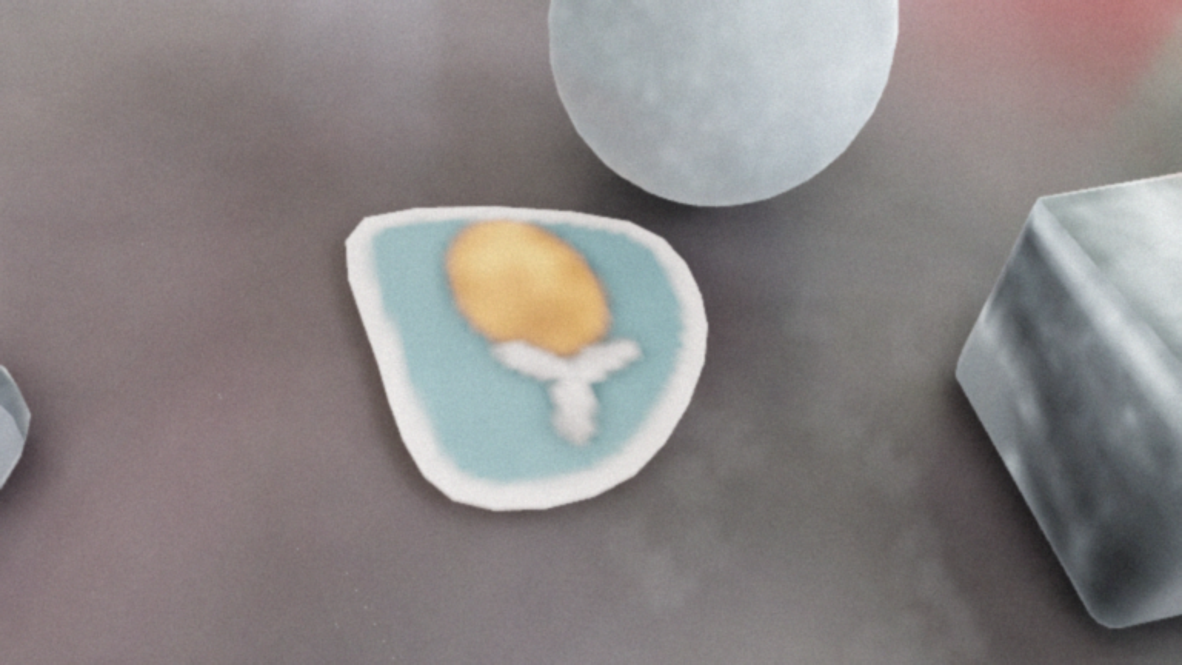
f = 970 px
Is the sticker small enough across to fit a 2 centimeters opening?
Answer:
No.
